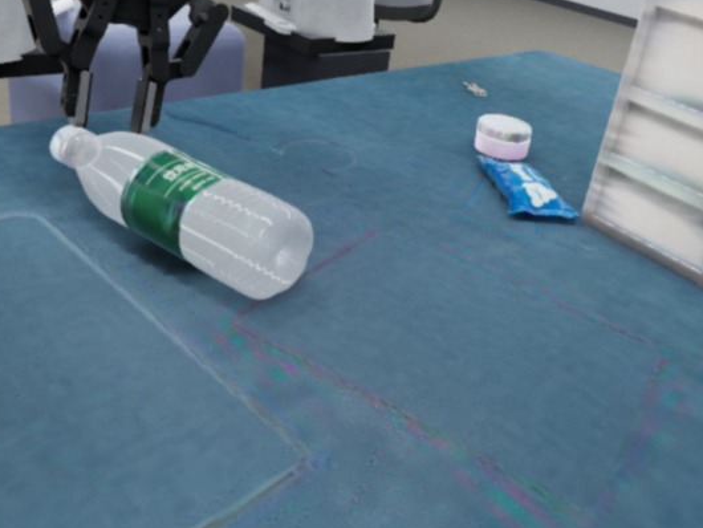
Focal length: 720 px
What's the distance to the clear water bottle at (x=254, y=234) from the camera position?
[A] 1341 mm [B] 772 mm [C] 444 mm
[C]
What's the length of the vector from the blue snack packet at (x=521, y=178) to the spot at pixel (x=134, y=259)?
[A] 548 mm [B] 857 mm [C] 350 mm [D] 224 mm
[C]
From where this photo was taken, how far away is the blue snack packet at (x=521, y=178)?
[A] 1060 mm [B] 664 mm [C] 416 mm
[B]
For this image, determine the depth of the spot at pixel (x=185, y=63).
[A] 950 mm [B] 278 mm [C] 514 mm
[C]
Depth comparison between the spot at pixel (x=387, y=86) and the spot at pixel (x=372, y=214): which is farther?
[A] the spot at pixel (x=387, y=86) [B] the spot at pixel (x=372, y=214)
[A]
